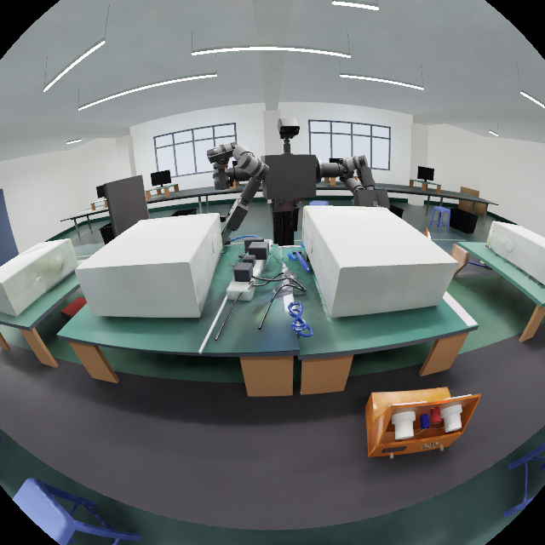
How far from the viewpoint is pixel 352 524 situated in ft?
1.796

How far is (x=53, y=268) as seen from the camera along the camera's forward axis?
2.209 feet

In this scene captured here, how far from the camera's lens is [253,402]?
1.695ft

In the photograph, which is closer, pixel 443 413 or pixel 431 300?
pixel 443 413

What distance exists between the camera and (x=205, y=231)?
62.0 centimetres

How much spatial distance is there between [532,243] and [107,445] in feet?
5.084

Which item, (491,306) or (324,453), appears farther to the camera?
(491,306)

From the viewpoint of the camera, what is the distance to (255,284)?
598 millimetres

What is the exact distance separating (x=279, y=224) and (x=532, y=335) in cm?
160.7

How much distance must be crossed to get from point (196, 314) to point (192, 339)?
0.216ft

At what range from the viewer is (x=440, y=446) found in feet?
1.046

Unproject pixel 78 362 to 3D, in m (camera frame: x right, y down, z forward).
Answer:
(-0.667, 0.309, 0.588)

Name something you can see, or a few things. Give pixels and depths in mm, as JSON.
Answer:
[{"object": "black power adapters", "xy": [245, 272], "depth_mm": 587}, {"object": "white power strip", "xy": [249, 291], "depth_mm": 568}]

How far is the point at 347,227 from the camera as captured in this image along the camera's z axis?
0.605 meters

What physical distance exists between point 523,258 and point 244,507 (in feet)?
4.108

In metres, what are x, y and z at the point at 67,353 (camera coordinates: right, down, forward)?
(-0.757, 0.301, 0.613)

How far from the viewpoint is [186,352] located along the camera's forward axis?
43.7cm

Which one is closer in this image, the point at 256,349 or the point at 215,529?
the point at 256,349
